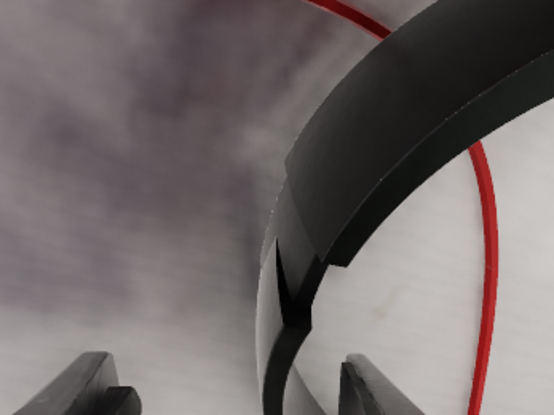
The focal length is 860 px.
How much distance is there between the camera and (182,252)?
0.151m

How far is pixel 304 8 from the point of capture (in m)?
0.128

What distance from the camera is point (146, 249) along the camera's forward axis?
0.486 ft

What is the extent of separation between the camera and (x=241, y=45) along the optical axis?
0.424 feet

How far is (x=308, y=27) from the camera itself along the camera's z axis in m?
0.130

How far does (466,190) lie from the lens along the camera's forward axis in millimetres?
158

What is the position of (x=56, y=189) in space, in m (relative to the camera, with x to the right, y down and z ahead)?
(-0.035, -0.003, 0.137)

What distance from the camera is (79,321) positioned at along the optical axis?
0.154m

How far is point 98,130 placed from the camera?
5.20 inches

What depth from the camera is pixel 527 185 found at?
0.161 meters

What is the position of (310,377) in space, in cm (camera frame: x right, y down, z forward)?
(0.7, 3.5, 17.9)

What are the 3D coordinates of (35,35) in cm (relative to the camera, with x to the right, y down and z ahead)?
(-3.4, -2.4, 12.1)

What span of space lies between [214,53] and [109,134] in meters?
0.021

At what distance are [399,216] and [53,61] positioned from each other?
6.9 centimetres

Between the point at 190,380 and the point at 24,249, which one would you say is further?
the point at 190,380

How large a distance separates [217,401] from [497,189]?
70mm

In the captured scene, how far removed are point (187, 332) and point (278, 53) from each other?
0.059 metres

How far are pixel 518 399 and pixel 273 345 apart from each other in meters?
0.097

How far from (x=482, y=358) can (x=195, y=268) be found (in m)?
0.069
